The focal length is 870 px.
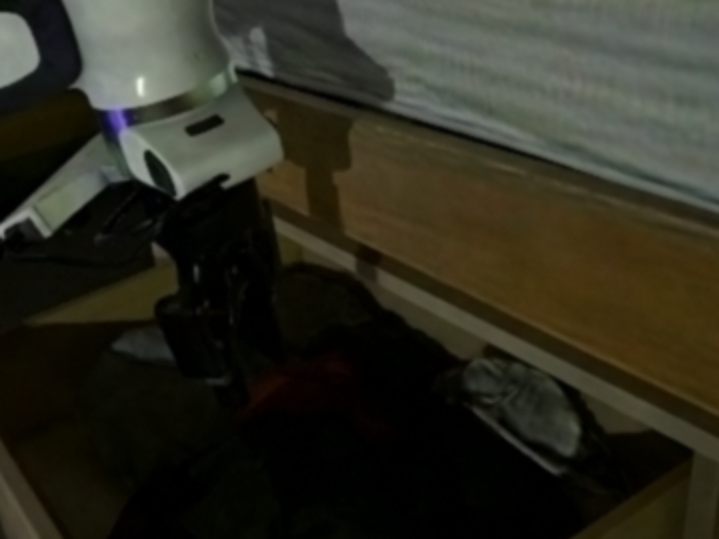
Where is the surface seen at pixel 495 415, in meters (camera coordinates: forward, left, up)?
(0.819, -0.118, -0.131)

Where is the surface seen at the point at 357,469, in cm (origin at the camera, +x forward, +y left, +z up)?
(67.9, 0.3, -15.3)

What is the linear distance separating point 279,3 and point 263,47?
0.053 metres

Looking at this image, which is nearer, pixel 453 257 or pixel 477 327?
pixel 453 257

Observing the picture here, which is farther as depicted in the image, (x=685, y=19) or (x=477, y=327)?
(x=477, y=327)

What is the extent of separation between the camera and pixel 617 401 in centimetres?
67.0

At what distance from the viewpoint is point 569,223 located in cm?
54.8

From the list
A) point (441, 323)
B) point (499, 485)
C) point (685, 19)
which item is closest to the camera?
point (685, 19)

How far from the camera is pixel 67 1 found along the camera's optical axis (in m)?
0.444

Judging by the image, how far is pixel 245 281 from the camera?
58.8cm

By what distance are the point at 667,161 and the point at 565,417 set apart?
0.365 meters

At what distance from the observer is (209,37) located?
483mm

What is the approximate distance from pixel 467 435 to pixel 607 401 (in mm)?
151

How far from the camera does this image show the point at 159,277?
1.015 meters

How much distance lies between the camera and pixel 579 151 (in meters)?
0.528

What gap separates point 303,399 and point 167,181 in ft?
1.262

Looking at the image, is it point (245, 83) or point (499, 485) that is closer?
point (499, 485)

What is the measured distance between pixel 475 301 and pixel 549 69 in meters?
0.300

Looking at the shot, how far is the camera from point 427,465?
2.308 feet

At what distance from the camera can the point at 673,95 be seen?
0.459 m

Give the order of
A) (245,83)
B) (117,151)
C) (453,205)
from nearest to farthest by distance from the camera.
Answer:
1. (117,151)
2. (453,205)
3. (245,83)

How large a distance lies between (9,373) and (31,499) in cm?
34.8

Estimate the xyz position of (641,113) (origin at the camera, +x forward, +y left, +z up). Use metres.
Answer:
(0.479, -0.141, 0.080)
